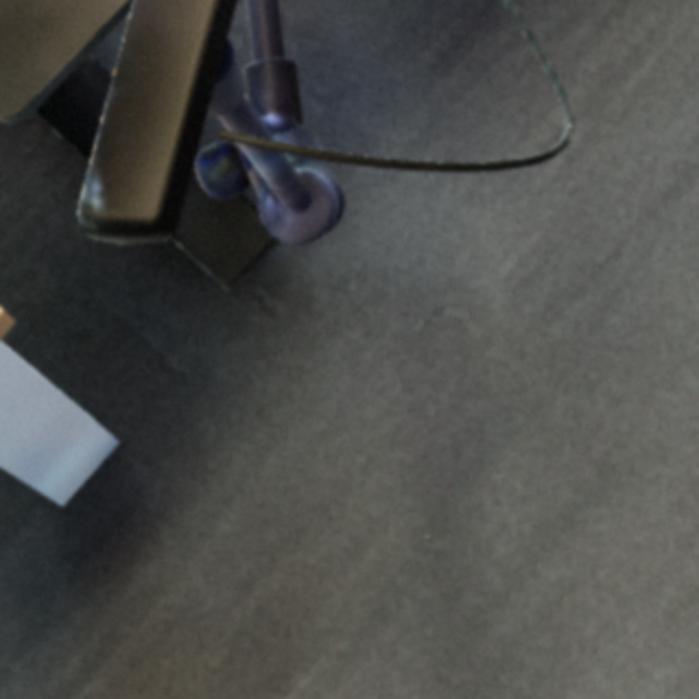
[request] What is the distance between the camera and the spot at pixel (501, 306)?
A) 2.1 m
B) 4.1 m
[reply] A)
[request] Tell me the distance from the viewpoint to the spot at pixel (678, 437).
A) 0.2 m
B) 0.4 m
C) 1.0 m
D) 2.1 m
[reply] D)
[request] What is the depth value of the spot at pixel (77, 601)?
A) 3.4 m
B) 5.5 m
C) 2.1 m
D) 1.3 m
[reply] C)
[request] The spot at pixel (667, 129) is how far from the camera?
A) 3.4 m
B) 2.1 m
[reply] B)
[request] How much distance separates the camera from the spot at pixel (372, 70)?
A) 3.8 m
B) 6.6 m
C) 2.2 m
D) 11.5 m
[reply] C)
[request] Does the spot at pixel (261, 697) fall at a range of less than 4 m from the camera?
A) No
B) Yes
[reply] B)
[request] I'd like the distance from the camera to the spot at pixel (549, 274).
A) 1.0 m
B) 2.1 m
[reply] B)
